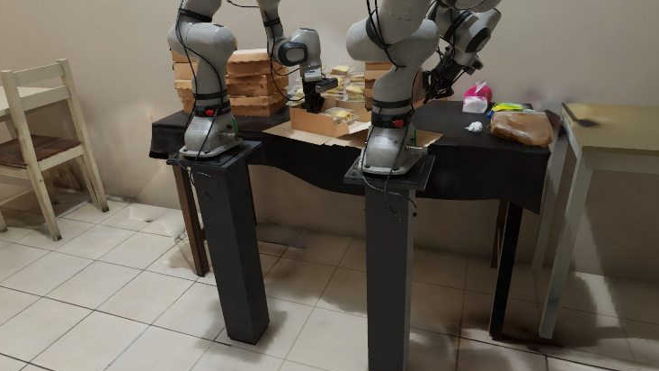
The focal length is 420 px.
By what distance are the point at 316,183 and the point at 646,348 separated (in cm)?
149.8

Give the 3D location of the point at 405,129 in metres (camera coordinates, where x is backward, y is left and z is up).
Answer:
(-1.214, -0.220, 0.161)

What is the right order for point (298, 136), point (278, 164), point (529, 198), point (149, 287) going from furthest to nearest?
point (149, 287) > point (278, 164) > point (298, 136) > point (529, 198)

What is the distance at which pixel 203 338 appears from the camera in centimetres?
182.5

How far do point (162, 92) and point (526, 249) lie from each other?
2.260 m

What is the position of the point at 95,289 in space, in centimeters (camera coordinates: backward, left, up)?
(-216.1, 118.5, -52.7)

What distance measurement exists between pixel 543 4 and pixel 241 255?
5.194ft

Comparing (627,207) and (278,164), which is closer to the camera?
(278,164)

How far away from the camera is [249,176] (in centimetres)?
255.0

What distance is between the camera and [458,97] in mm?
2002

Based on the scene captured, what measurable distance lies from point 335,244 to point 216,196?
43.93 inches

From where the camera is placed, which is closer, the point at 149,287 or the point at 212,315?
the point at 212,315

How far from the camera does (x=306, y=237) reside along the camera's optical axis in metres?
2.548

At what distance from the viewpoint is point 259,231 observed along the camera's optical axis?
262.5 cm

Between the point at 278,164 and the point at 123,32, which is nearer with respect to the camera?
the point at 278,164

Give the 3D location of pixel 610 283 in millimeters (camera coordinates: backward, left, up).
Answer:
(-2056, -1395, -484)

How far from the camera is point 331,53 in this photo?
6.978ft

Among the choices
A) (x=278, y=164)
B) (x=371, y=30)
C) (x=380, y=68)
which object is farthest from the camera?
(x=380, y=68)

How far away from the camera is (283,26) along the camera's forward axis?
7.070 feet

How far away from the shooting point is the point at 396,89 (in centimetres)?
116.8

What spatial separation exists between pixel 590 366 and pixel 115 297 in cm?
213.1

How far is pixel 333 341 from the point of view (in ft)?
5.828

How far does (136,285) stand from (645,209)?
2.495 meters
